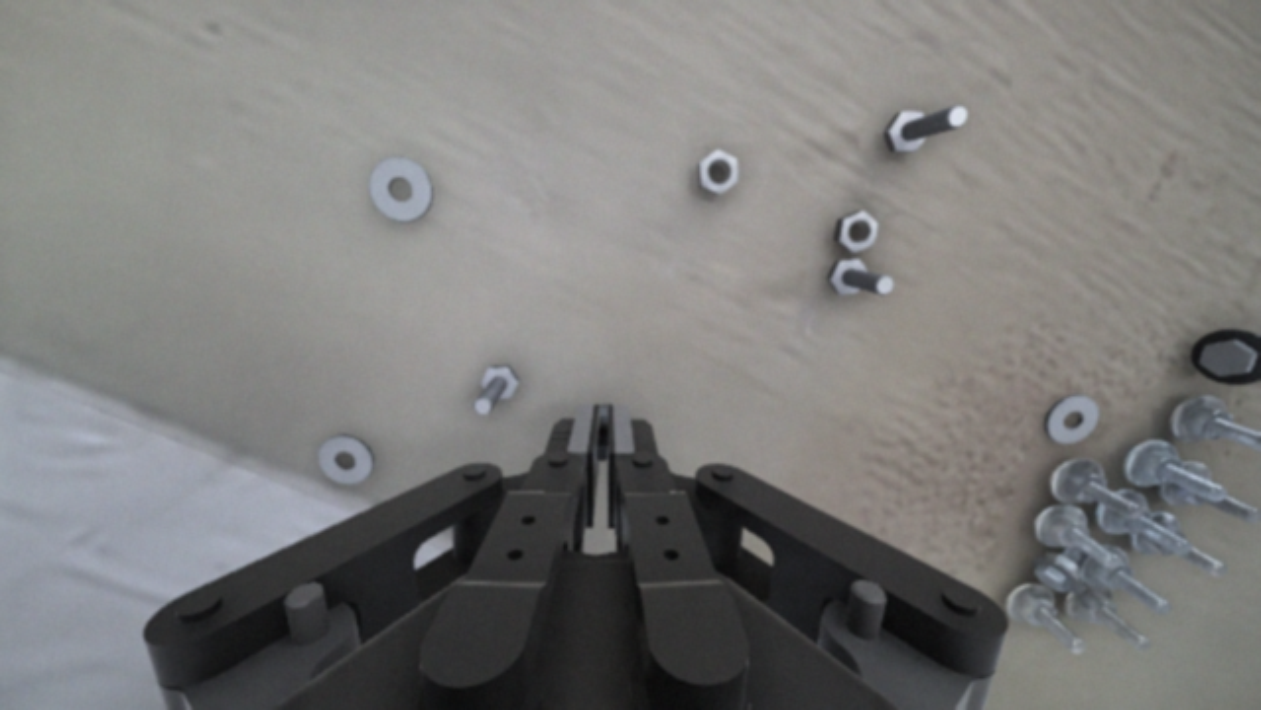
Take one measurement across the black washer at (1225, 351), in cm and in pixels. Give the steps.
Physical size ≈ 2.0 cm
Opposite edges: (1225, 329), (1225, 384)
Apparent size = 384 - 329 = 55 px
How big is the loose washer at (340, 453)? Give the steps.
Physical size ≈ 2.0 cm
Opposite edges: (326, 439), (365, 478)
Apparent size = √((365 - 326)² + (478 - 439)²) = 55 px
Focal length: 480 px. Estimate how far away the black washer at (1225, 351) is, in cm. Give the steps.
Distance from the camera = focal length × physical size / apparent size = 480 × 2.0 / 55 = 17.5 cm
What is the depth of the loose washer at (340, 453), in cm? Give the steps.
Distance from the camera = focal length × physical size / apparent size = 480 × 2.0 / 55 = 17.5 cm
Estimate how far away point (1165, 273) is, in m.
0.173
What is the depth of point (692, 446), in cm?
18.5
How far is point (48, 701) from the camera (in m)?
0.103
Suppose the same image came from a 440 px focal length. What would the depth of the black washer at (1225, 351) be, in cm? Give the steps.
Distance from the camera = focal length × physical size / apparent size = 440 × 2.0 / 55 = 16.0 cm
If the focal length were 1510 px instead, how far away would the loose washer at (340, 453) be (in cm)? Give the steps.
Distance from the camera = focal length × physical size / apparent size = 1510 × 2.0 / 55 = 54.9 cm
